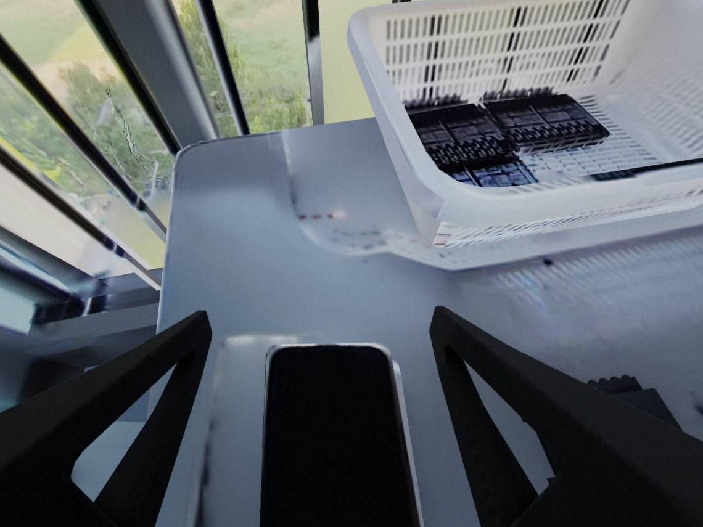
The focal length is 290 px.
Q1. Distance between end-effector fingertips and point [631, 200]?
[A] 121 mm
[B] 202 mm
A1. B

Q2. What's the depth of point [524, 17] in this frame?
[A] 548 mm
[B] 333 mm
A2. B

Q3. In order to align with point [573, 179], should the arm translate left or right?
[A] left
[B] right
A3. B

Q4. Would the hand remain short of point [573, 179] following a 30 mm forward move along its axis?
[A] Yes
[B] No
A4. A

Q5. How far sideways must you move the gripper to be aligned with point [524, 17]?
[A] 233 mm to the right
[B] 233 mm to the left
A5. A

Q6. Looking through the wrist camera, do I go up or down to face point [573, 179] head-on?
[A] up
[B] down
A6. A

Q7. In the wrist-mounted camera's frame, is an up or a down shift needed to point at point [524, 17]?
[A] down
[B] up
A7. B

